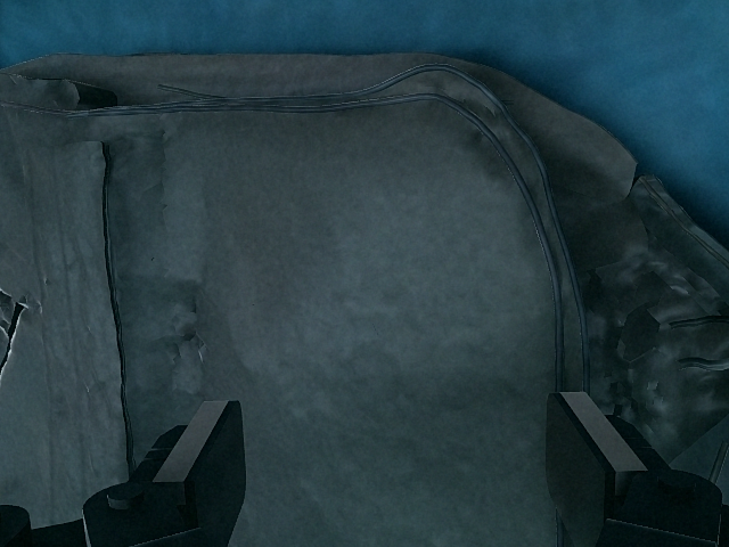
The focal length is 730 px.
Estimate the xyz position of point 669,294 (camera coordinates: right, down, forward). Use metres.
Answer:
(0.085, 0.006, 0.203)

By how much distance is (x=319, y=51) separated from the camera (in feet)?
0.838

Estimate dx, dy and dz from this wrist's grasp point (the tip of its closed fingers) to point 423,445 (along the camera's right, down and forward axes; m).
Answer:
(0.011, 0.014, 0.058)

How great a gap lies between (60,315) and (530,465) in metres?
0.167

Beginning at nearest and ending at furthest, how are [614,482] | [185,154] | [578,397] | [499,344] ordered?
1. [614,482]
2. [578,397]
3. [499,344]
4. [185,154]

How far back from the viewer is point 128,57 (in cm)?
25.8

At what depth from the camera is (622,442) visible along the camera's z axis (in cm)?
12.1

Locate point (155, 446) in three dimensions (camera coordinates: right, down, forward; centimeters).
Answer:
(-3.9, 3.2, 13.6)

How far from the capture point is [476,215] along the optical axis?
0.623ft

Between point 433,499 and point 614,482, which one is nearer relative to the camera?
point 614,482

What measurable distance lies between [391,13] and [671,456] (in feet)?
0.530

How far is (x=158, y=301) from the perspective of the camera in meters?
0.250

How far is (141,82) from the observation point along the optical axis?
0.256 meters

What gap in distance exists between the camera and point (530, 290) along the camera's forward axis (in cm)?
18.6

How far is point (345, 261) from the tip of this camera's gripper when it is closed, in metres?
0.072

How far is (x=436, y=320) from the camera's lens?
200mm

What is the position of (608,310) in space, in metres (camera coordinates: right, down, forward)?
(0.067, 0.010, 0.200)

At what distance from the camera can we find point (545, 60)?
0.727ft

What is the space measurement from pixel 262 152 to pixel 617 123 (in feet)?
0.350

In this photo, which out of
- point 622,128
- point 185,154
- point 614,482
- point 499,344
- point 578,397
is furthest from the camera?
point 185,154

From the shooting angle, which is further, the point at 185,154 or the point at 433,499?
the point at 185,154

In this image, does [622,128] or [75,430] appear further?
[75,430]

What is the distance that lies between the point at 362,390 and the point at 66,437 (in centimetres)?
12.0

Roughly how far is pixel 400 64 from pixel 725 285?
0.110 metres

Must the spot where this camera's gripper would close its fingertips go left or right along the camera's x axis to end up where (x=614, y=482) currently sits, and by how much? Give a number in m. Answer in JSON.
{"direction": "right", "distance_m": 0.032}

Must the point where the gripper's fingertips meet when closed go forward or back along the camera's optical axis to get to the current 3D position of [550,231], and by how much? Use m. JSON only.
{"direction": "forward", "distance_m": 0.035}

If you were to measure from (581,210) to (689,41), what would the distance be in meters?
0.056
